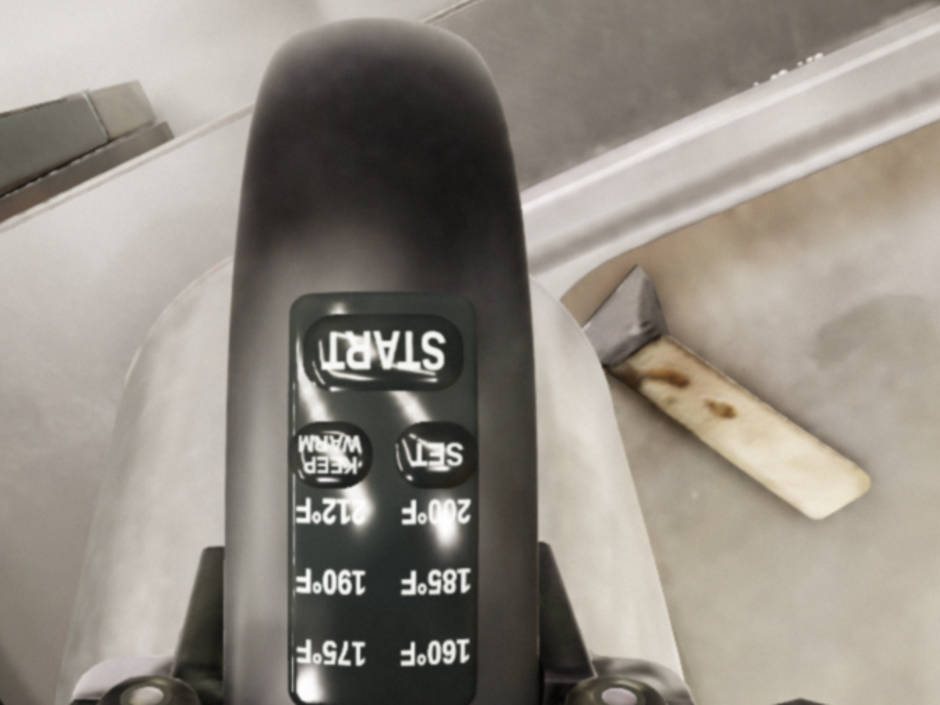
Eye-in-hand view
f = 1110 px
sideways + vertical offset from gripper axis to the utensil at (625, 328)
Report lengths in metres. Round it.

Shift 0.12 m right and 0.05 m down.

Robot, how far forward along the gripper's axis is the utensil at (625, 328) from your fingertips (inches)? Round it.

About 13 in along the axis.

